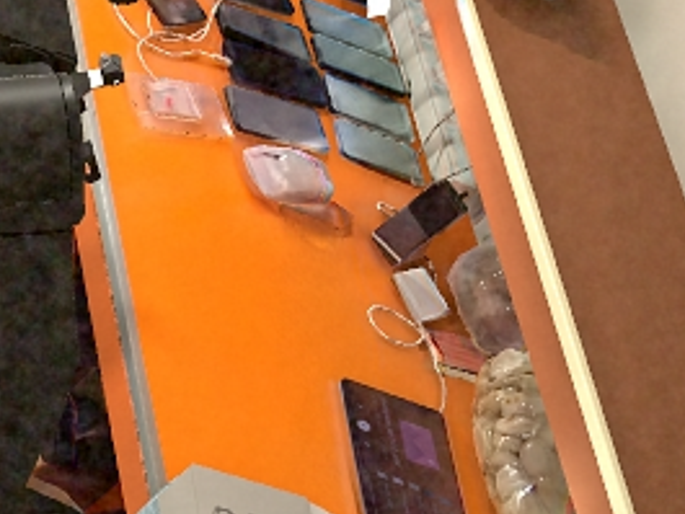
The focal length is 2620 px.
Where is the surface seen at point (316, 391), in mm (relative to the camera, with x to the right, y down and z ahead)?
(-32, 164, 3203)

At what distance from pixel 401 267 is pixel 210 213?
33.3 centimetres

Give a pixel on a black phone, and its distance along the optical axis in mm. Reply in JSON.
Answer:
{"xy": [244, 73], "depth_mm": 3476}

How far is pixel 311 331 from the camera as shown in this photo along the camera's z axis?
3266mm

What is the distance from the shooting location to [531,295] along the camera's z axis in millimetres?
3056

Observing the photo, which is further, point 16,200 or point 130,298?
point 130,298

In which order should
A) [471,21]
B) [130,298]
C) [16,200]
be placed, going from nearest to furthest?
1. [16,200]
2. [130,298]
3. [471,21]

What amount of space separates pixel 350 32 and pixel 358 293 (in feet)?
1.633

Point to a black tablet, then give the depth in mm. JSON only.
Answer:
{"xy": [396, 445], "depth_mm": 3234}

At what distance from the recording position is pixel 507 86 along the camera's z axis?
10.581 ft

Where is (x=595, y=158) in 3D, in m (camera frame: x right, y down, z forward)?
(0.315, -0.122, 3.268)

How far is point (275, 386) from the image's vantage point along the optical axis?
3154 millimetres

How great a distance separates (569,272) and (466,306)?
0.410 metres

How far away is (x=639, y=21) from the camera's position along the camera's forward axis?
3.513 meters

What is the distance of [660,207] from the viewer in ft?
10.847

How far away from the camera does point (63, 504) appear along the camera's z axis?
232.7 centimetres

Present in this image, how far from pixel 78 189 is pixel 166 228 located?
90.0cm

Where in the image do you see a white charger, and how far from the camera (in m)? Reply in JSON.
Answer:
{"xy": [422, 303], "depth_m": 3.443}

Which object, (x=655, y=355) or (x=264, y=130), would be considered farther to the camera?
(x=264, y=130)

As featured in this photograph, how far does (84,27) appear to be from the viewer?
331.4 cm
